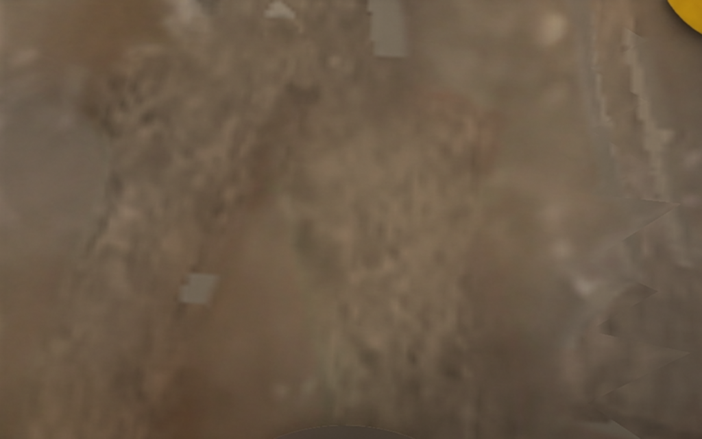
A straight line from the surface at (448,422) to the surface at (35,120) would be ten centimetres long.
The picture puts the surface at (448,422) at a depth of twelve centimetres.
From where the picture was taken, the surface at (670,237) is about thirteen centimetres away.
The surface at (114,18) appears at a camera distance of fourteen centimetres.
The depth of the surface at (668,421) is twelve centimetres.
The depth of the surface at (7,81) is thirteen centimetres.
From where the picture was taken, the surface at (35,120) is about thirteen centimetres away.
